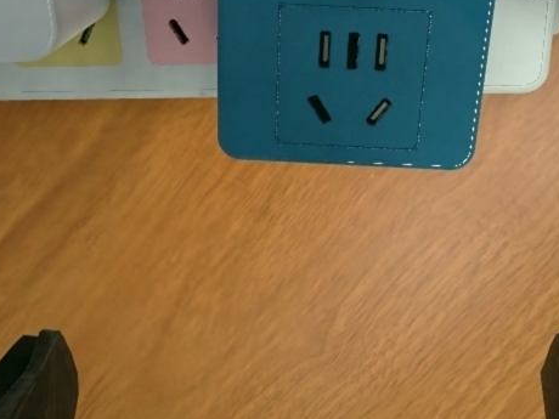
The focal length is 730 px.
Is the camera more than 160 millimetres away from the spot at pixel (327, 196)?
yes
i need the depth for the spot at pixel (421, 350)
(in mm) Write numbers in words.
two hundred ninety-five millimetres
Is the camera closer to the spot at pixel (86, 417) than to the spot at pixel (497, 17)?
no
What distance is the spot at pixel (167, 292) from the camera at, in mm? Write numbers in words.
two hundred eighty-nine millimetres
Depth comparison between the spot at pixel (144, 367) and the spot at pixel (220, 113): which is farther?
the spot at pixel (144, 367)
